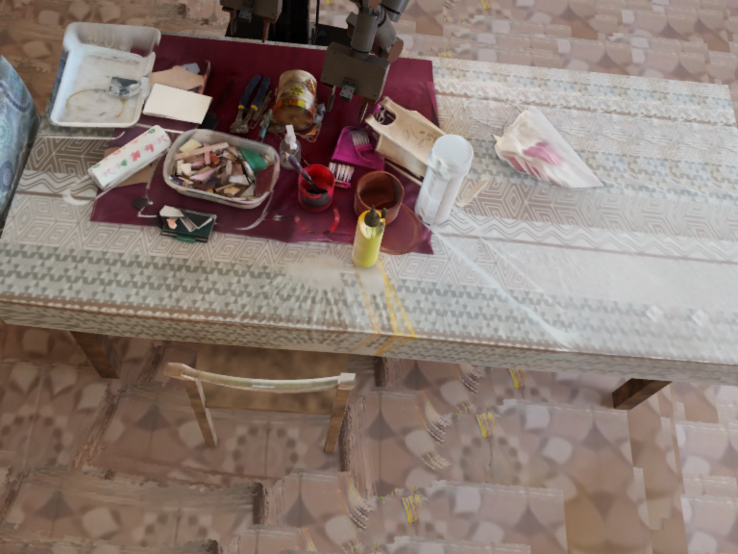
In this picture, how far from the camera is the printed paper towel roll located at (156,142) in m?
2.04m
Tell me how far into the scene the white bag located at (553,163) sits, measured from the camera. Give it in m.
2.16m
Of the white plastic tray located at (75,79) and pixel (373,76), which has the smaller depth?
pixel (373,76)
